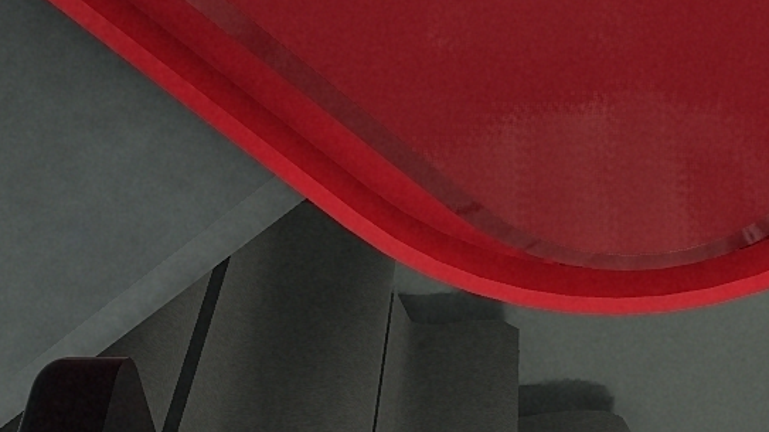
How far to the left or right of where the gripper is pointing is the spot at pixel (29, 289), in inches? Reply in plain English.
Seen from the wrist camera, the spot at pixel (29, 289) is offset from the fingertips by 2.2 inches left.

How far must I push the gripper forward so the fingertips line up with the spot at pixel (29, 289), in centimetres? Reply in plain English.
Along the gripper's pointing direction, the spot at pixel (29, 289) lies ahead of the fingertips by 3.5 centimetres.

